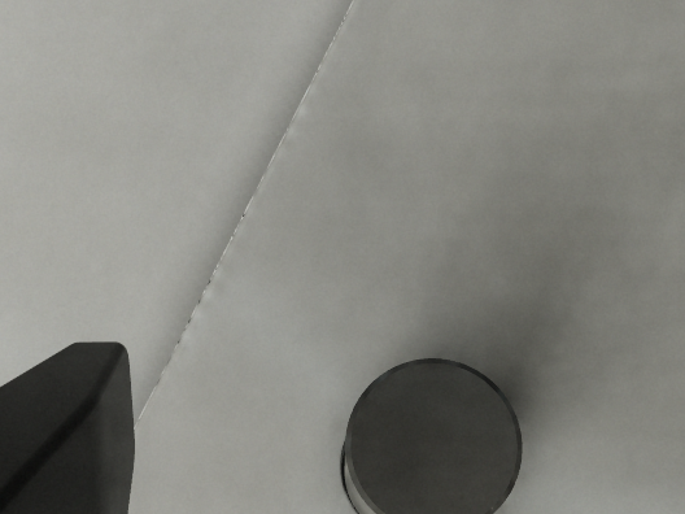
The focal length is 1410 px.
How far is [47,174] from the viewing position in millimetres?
183

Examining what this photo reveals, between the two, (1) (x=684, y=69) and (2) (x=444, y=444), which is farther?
(1) (x=684, y=69)

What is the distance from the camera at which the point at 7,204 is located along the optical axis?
0.599 ft

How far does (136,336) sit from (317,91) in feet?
0.128

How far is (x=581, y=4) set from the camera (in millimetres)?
173

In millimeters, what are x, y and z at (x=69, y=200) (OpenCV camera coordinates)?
(-36, -7, 183)

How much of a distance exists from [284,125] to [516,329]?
0.140 ft

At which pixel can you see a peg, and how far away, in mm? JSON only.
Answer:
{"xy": [401, 473], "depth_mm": 127}

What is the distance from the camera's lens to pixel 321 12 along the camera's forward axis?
0.188m

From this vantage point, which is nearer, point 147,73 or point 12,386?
point 12,386

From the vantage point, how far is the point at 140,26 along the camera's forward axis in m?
0.187

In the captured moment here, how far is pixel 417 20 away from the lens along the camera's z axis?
17.3 centimetres

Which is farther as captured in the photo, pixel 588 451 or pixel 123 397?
pixel 588 451

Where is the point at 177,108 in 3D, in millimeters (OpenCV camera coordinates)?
(-22, -20, 185)

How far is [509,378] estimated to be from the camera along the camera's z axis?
16.4 cm

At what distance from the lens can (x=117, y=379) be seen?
0.334ft

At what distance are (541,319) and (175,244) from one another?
0.048m
